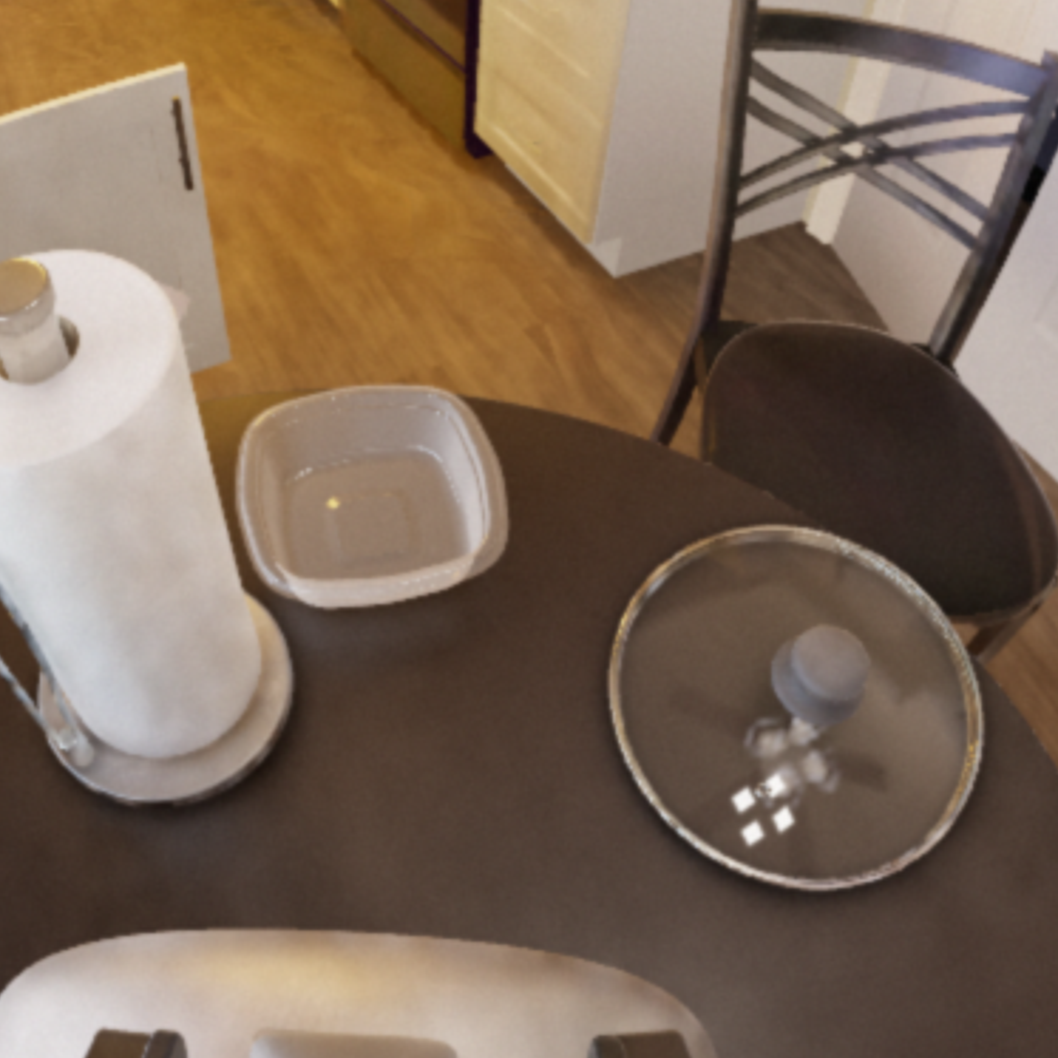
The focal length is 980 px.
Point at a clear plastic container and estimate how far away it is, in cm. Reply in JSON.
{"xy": [344, 537], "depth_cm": 68.9}
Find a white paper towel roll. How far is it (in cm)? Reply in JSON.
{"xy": [83, 548], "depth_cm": 39.9}
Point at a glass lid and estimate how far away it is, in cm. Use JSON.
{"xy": [829, 716], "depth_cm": 56.1}
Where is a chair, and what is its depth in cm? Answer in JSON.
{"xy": [838, 435], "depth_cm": 111.5}
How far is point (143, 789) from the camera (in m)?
0.550
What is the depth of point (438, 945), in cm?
23.8
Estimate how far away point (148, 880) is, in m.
0.530
